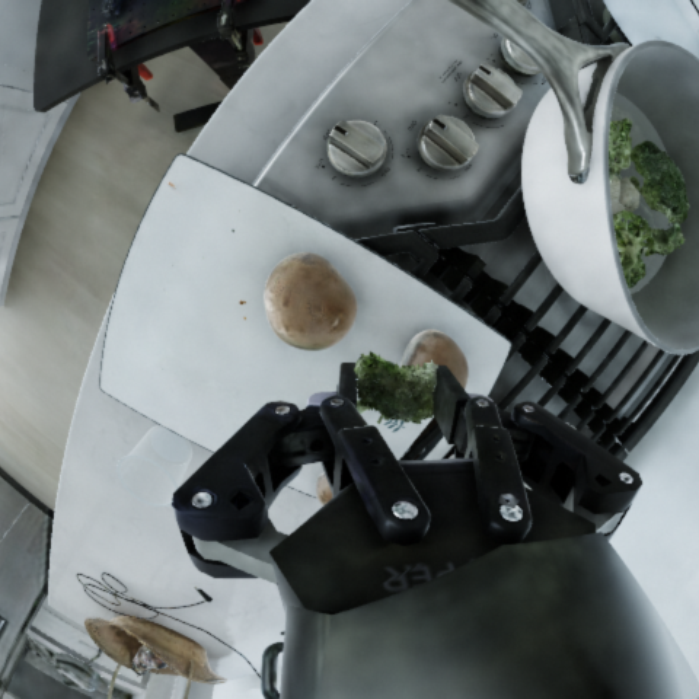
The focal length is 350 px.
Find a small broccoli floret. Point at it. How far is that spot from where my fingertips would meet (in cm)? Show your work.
Where the fingertips would meet: pixel (392, 379), depth ~ 17.1 cm
Small broccoli floret: pixel (395, 398), depth ~ 15.2 cm
Forward = object depth - fingertip depth = 15.2 - 17.1 = -1.9 cm
Right of the fingertips ~ -0.2 cm
Down from the fingertips ~ 0.6 cm
Total distance = sqrt(forward**2 + right**2 + down**2) = sqrt((-1.9)**2 + (-0.2)**2 + 0.6**2) = 2.0 cm
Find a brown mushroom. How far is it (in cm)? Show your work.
Pixel: (296, 284)
Edge pixels: (273, 269), (343, 339)
Span in the image = sqrt((343 - 273)**2 + (339 - 269)**2) = 99 px
Actual span ~ 5.9 cm
Depth = focal length * actual span / span in the image = 350 * 5.9 / 99 = 20.9 cm
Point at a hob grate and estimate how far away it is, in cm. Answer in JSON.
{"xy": [500, 227], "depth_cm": 22.9}
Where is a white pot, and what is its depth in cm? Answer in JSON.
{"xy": [685, 299], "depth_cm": 18.2}
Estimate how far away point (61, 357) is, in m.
1.353
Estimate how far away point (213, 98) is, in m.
0.974
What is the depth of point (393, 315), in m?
0.247
